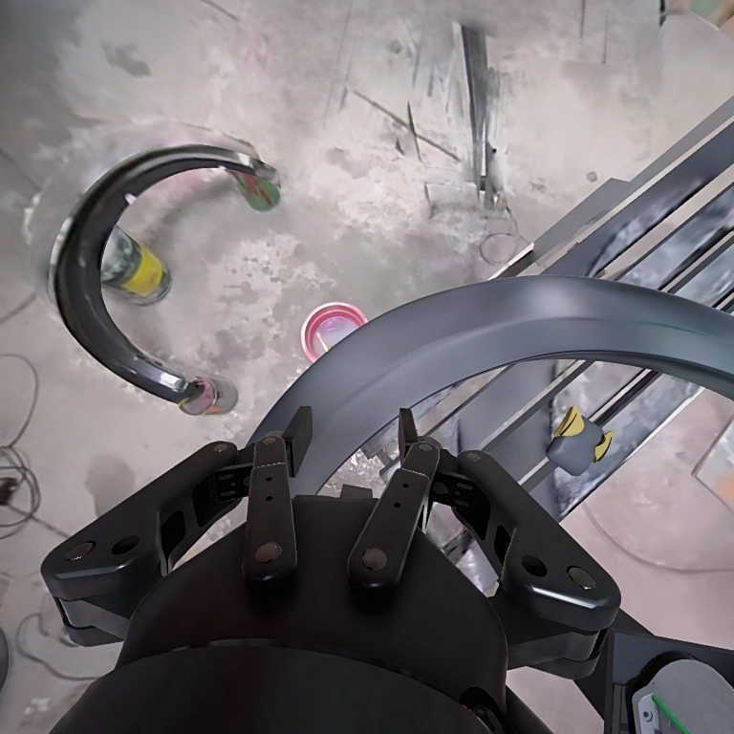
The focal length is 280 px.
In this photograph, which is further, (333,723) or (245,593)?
(245,593)

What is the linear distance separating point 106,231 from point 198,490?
142.6 centimetres

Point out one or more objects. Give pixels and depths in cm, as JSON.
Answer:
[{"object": "dark sanding block", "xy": [577, 450], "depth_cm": 36.8}]

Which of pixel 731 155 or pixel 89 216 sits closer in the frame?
pixel 731 155

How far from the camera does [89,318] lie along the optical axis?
3.291 ft

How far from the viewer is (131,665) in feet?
0.119

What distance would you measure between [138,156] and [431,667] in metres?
1.676

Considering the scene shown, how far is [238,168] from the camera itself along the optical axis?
112.7cm

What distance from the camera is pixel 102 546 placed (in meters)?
0.073

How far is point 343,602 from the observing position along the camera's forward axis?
0.064m

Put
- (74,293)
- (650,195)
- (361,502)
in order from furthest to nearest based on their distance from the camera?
(74,293) > (650,195) > (361,502)

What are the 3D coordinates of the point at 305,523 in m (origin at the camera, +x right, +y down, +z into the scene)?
(-0.018, 0.047, 0.084)

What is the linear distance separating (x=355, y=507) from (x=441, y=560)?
2.9 centimetres

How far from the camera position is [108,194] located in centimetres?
108.2

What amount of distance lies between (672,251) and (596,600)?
0.597 m

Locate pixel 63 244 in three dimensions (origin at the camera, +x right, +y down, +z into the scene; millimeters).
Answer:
(-1124, -455, 1043)

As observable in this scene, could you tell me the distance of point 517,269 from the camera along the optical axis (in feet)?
1.899

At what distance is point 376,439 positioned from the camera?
1.260 feet
